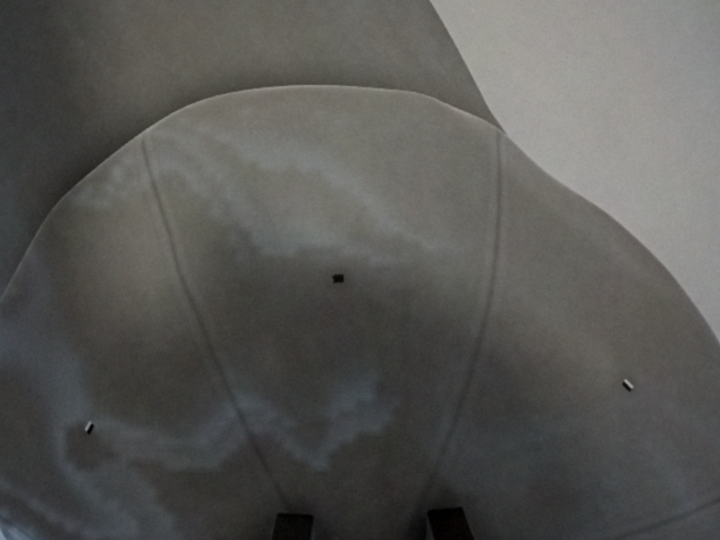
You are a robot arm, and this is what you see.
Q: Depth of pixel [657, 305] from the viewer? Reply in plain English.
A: Depth: 17.5 cm.
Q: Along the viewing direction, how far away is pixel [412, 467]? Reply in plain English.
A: About 13.5 cm from the camera.
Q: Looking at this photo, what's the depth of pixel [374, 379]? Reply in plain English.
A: The depth is 13.7 cm.
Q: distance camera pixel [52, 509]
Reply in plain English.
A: Depth: 14.9 cm.
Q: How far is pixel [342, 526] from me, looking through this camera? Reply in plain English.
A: It's 13.5 cm away.
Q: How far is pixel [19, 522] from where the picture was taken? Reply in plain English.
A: Roughly 15.4 cm from the viewpoint.
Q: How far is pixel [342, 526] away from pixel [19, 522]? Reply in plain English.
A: I'd say 7.0 cm.
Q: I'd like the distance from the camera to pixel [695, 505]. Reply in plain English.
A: 15.2 cm, roughly.
